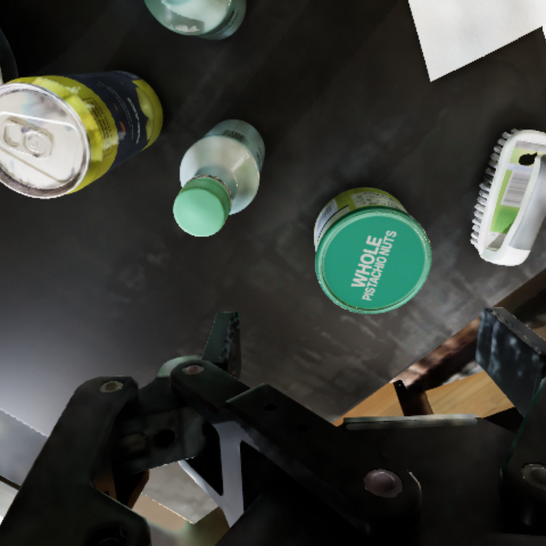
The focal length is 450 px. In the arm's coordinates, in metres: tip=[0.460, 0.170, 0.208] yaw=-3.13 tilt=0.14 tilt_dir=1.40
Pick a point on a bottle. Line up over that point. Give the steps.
Bottle: pixel (237, 166)
Going straight down, the gripper lands at: (318, 179)
Gap right in the picture ~ -0.054 m
Gap up in the picture ~ 0.034 m
Picture right, in the arm's axes = (cos(yaw), sin(yaw)) = (cos(-3.13), sin(-3.13)) = (-1.000, -0.012)
Picture up, in the arm's axes = (-sin(yaw), cos(yaw)) = (0.012, -1.000)
Move = gap right * picture right + gap up * picture up = -0.054 * (-1.000, -0.012) + 0.034 * (0.012, -1.000) = (0.054, -0.033) m
Goal = tip + move = (0.460, 0.170) + (0.054, -0.033) = (0.514, 0.137) m
Length of the move = sqrt(0.054**2 + (-0.033)**2) = 0.063 m
Lined up to begin with (within 0.02 m)? 0.063 >= 0.02, so no
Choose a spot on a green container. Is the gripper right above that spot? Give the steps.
Green container: pixel (395, 255)
Going straight down, the gripper lands at: (318, 179)
Gap right in the picture ~ 0.056 m
Gap up in the picture ~ -0.042 m
Picture right, in the arm's axes = (cos(yaw), sin(yaw)) = (cos(-3.13), sin(-3.13)) = (-1.000, -0.012)
Picture up, in the arm's axes = (-sin(yaw), cos(yaw)) = (0.012, -1.000)
Move = gap right * picture right + gap up * picture up = 0.056 * (-1.000, -0.012) + (-0.042) * (0.012, -1.000) = (-0.057, 0.041) m
Goal = tip + move = (0.460, 0.170) + (-0.057, 0.041) = (0.403, 0.211) m
Length of the move = sqrt((-0.057)**2 + 0.041**2) = 0.070 m
Lined up (within 0.02 m)? 0.070 >= 0.02, so no
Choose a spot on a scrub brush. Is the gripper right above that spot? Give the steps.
Scrub brush: pixel (516, 173)
Going straight down, the gripper lands at: (318, 179)
Gap right in the picture ~ 0.151 m
Gap up in the picture ~ 0.011 m
Picture right, in the arm's axes = (cos(yaw), sin(yaw)) = (cos(-3.13), sin(-3.13)) = (-1.000, -0.012)
Picture up, in the arm's axes = (-sin(yaw), cos(yaw)) = (0.012, -1.000)
Move = gap right * picture right + gap up * picture up = 0.151 * (-1.000, -0.012) + 0.011 * (0.012, -1.000) = (-0.151, -0.013) m
Goal = tip + move = (0.460, 0.170) + (-0.151, -0.013) = (0.309, 0.157) m
Length of the move = sqrt((-0.151)**2 + (-0.013)**2) = 0.152 m
Lined up (within 0.02 m)? 0.152 >= 0.02, so no
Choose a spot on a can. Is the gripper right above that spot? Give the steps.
Can: pixel (79, 126)
Going straight down, the gripper lands at: (318, 179)
Gap right in the picture ~ -0.126 m
Gap up in the picture ~ 0.059 m
Picture right, in the arm's axes = (cos(yaw), sin(yaw)) = (cos(-3.13), sin(-3.13)) = (-1.000, -0.012)
Picture up, in the arm's axes = (-sin(yaw), cos(yaw)) = (0.012, -1.000)
Move = gap right * picture right + gap up * picture up = -0.126 * (-1.000, -0.012) + 0.059 * (0.012, -1.000) = (0.127, -0.057) m
Goal = tip + move = (0.460, 0.170) + (0.127, -0.057) = (0.587, 0.113) m
Length of the move = sqrt(0.127**2 + (-0.057)**2) = 0.139 m
Lined up (within 0.02 m)? 0.139 >= 0.02, so no
